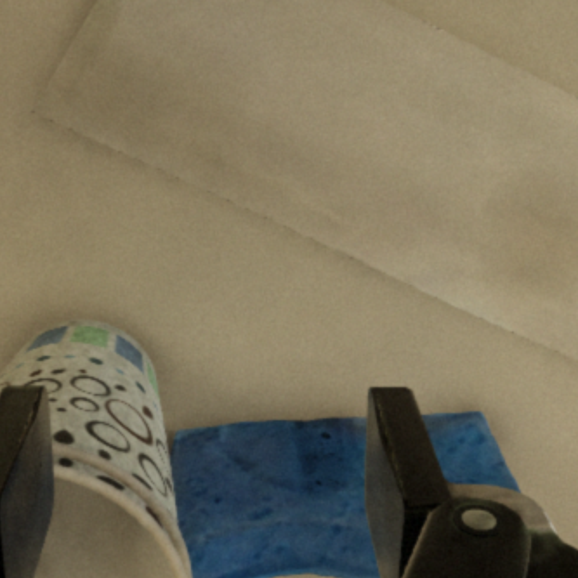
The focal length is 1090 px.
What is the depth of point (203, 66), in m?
0.36
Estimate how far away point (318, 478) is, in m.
0.37
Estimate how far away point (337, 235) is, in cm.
37.8
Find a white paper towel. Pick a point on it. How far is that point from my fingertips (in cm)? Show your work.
Where the fingertips would meet: pixel (207, 434), depth ≈ 17.6 cm
White paper towel: pixel (261, 87), depth ≈ 36.0 cm
Forward = object depth − fingertip depth = 36.0 − 17.6 = 18.4 cm
Right of the fingertips ≈ 1.4 cm
Down from the fingertips ≈ -8.2 cm
Straight-line distance = √(forward² + right² + down²) = √(18.4² + 1.4² + (-8.2)²) = 20.2 cm
